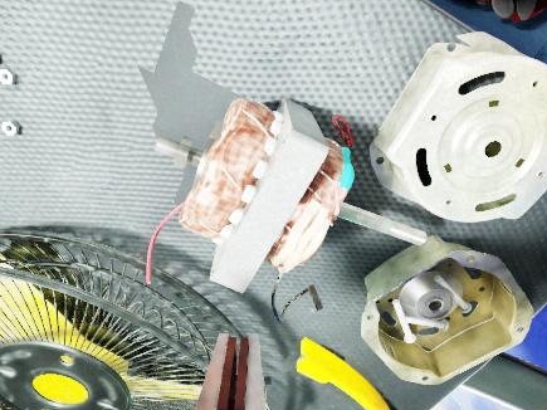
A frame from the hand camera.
| camera range to the wire fan guard seen at (72, 243) (m) | 0.204 |
| the spot at pixel (154, 184) depth value (m) | 0.242 |
| the yellow curved band seen at (316, 367) distance from lens (m) | 0.277 |
| the metal housing seen at (420, 296)-the spot at pixel (181, 64) closer to camera | spot at pixel (181, 64) |
| dist the fan component seen at (103, 382) to the wire fan guard seen at (72, 243) (m) | 0.124 |
| viewer distance to the grey stator seen at (286, 172) (m) | 0.158 |
| the fan component seen at (103, 382) camera distance (m) | 0.270 |
